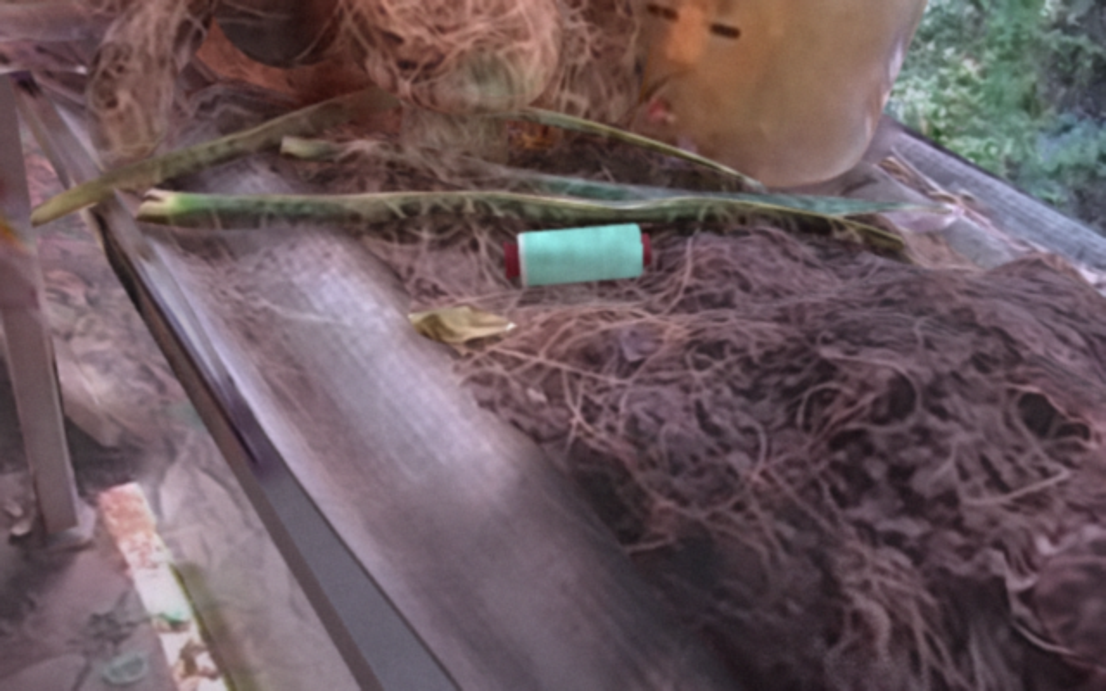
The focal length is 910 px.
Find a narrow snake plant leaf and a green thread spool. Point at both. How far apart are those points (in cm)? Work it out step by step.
Narrow snake plant leaf: pixel (277, 216), depth ≈ 34.2 cm
Green thread spool: pixel (564, 256), depth ≈ 33.0 cm
Difference in the image plane ≈ 10.9 cm
Depth difference = 34.2 − 33.0 = 1.2 cm
Total distance = √(difference in the image plane² + depth difference²) = √(10.9² + 1.2²) = 11.0 cm
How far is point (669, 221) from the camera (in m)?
0.372
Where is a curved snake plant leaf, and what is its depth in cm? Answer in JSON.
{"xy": [586, 128], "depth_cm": 39.2}
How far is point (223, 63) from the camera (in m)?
0.440
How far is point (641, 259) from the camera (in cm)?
33.3
